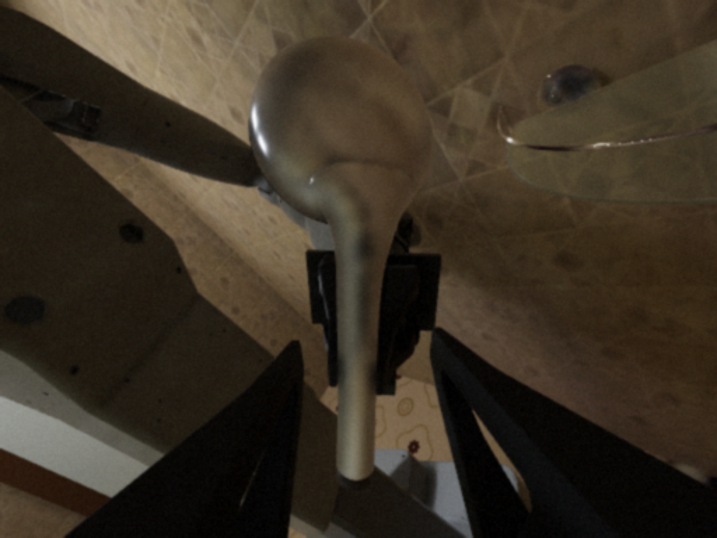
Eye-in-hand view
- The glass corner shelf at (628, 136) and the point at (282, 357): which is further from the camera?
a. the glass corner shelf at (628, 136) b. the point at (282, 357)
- a
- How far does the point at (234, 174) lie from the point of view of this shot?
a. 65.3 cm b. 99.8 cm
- a
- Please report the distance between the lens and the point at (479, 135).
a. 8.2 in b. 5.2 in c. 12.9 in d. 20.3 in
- d
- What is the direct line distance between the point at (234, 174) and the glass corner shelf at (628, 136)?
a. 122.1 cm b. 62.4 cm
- b
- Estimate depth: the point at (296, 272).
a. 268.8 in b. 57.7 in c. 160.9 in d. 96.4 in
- b
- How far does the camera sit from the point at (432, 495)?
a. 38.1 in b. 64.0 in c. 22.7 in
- a
